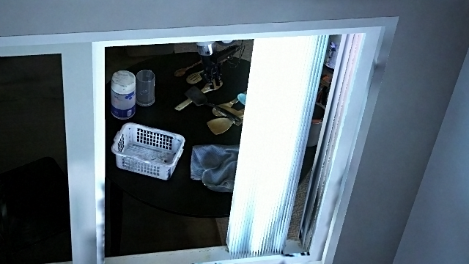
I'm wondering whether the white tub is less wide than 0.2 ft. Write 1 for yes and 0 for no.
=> 0
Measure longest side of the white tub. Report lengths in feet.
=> Roughly 0.8 ft.
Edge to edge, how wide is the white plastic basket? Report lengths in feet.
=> Roughly 0.9 ft.
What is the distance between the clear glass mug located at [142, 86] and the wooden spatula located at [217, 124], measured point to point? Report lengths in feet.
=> Roughly 1.3 ft.
